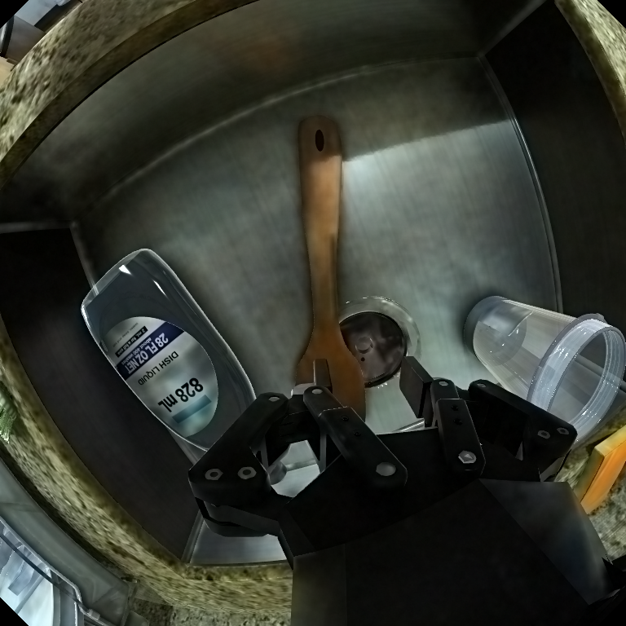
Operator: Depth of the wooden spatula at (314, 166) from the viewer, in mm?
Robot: 236
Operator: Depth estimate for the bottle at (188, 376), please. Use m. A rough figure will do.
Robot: 0.24
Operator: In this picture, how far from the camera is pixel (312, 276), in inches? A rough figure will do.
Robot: 10
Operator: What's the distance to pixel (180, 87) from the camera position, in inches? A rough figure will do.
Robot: 6
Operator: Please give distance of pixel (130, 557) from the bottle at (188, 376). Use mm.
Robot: 236
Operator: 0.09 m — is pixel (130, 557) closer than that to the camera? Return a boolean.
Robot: false
